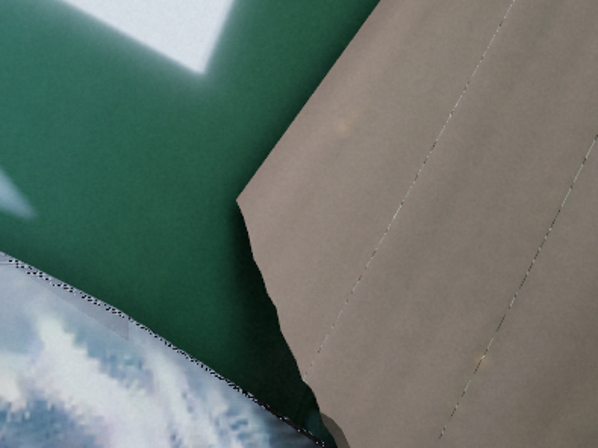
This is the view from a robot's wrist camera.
How far does the camera sit from the spot at (580, 202)?
[a] 143 centimeters
[b] 52 centimeters
[c] 31 centimeters
[d] 86 centimeters
-> [c]
What depth would a depth sensor at the camera report for the spot at (597, 14)?
[a] 34 centimeters
[b] 18 centimeters
-> [a]
what is distance of the spot at (9, 308) to the camera
[a] 71 centimeters
[b] 34 centimeters
-> [b]
Is the spot at (560, 301) more remote from the camera than the spot at (47, 291)?
[a] No
[b] Yes
-> [a]
Which one's further back, the spot at (533, 364) or the spot at (356, 177)?
[a] the spot at (356, 177)
[b] the spot at (533, 364)
-> [a]
